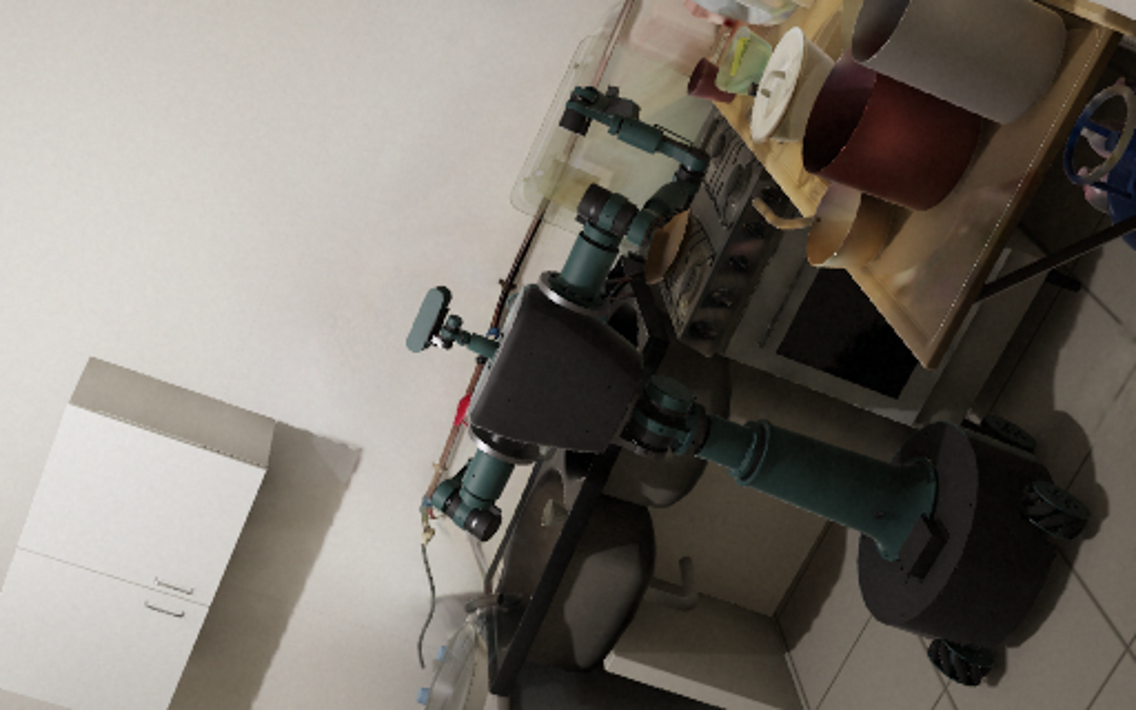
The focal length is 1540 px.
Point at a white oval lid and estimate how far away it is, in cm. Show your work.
Location: (782, 65)
Edges: (759, 143), (798, 26)
Apparent span = √((798 − 759)² + (143 − 26)²) = 123 px
True span ≈ 24.3 cm
Distance = focal length × true span ÷ apparent span = 1540 × 24.3 ÷ 123 = 304.2 cm
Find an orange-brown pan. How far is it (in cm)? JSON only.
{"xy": [868, 220], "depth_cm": 251.0}
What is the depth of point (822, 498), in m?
3.410
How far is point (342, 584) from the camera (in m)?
4.464
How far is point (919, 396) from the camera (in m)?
3.692
